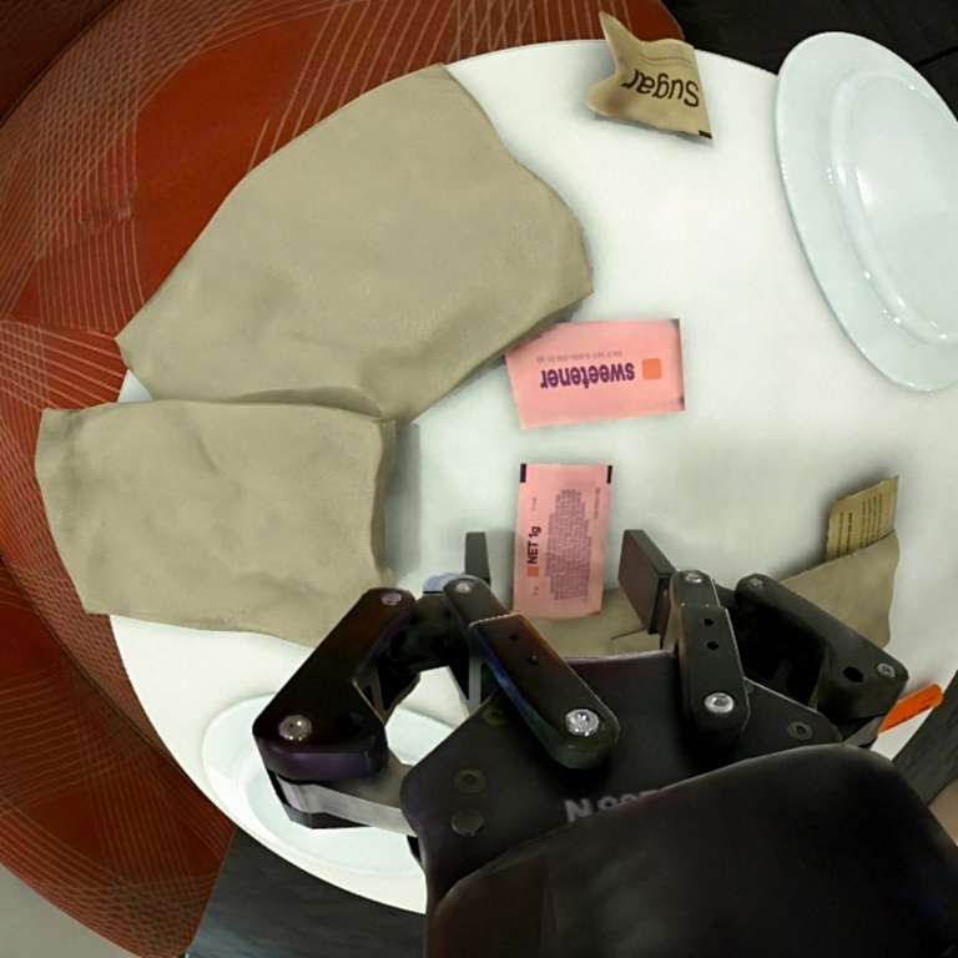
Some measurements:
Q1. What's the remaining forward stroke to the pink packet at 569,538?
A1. About 0.5 cm

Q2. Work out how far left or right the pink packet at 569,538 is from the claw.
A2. 0.7 cm to the right

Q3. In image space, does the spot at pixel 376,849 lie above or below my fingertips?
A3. Below

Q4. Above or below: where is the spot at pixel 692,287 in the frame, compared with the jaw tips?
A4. Above

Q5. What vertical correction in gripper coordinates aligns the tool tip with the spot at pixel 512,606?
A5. 2.9 cm down

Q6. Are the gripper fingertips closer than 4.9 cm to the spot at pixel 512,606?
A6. Yes

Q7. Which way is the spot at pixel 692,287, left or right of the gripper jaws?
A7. Right

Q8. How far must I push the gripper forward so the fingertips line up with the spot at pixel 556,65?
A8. About 0.8 cm

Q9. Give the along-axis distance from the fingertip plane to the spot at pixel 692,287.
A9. About 0.9 cm

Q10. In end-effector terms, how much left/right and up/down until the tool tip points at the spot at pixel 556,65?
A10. 0.1 cm to the right; 18.2 cm up

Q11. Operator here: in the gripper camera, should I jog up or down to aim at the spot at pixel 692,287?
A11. Up

